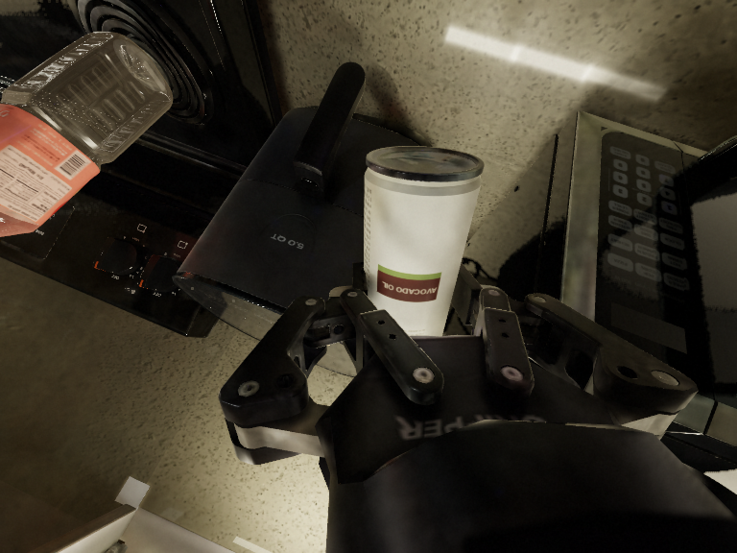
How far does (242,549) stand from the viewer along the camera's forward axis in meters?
0.402

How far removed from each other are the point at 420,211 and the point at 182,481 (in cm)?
56.0

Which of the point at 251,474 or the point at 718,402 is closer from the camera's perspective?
the point at 718,402

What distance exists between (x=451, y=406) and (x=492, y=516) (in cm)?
4.1

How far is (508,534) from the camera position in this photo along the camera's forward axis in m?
0.033

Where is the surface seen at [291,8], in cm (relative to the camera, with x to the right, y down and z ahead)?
(-8.4, -29.0, 29.8)

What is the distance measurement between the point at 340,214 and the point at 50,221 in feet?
1.639

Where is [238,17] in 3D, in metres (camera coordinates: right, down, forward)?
(-0.139, -0.276, 0.294)

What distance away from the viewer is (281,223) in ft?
0.971

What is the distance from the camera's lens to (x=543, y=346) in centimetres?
12.9

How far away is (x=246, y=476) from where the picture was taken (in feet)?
1.430

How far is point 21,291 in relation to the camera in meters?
0.519

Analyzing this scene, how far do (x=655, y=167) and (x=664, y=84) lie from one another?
8.4 cm

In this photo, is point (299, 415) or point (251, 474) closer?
point (299, 415)

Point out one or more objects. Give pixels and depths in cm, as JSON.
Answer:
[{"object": "black appliance", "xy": [305, 146], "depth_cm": 27.1}, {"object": "large clear bottle", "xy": [81, 126], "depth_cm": 29.1}]

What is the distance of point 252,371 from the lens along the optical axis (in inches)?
3.27

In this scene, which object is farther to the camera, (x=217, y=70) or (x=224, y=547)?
(x=224, y=547)

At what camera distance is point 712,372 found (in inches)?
6.40
